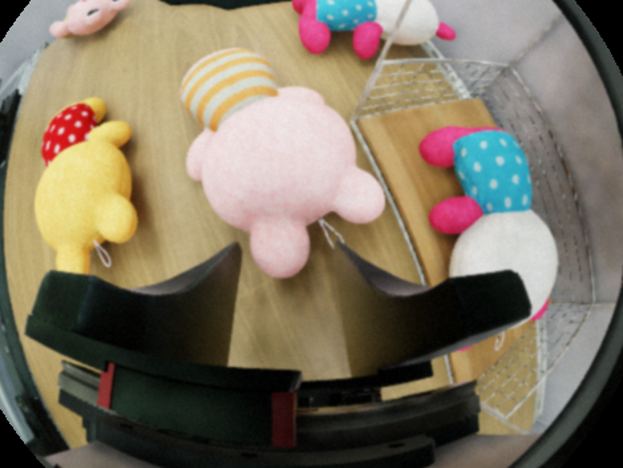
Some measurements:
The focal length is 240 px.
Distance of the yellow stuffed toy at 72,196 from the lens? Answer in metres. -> 0.113 m
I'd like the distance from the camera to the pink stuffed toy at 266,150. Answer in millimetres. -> 122 mm
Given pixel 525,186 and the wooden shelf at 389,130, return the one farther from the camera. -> the wooden shelf at 389,130
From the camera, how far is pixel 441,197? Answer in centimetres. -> 19.8 cm
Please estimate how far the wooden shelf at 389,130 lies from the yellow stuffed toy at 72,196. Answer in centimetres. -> 26.6 cm
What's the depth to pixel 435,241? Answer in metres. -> 0.193 m
